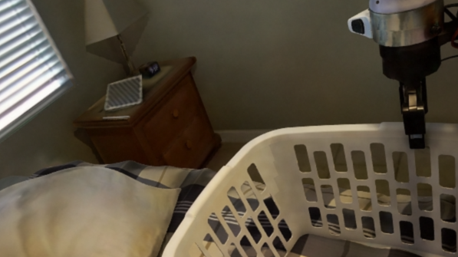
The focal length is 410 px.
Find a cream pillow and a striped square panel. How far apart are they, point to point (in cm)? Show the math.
Cream pillow: pixel (49, 238), depth ≈ 94.5 cm
Striped square panel: pixel (130, 97), depth ≈ 209.2 cm
Offset across the image ≈ 44.6 cm
Depth offset = 209.2 - 94.5 = 114.7 cm
Total distance = sqrt(offset across the image^2 + depth offset^2) = sqrt(44.6^2 + 114.7^2) = 123.1 cm
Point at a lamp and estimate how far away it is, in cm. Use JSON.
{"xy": [107, 17], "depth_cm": 214.3}
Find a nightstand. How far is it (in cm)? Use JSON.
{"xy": [196, 138], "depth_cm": 242.0}
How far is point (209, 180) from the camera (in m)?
1.12
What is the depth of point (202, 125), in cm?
246.4
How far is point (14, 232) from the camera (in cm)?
95.2
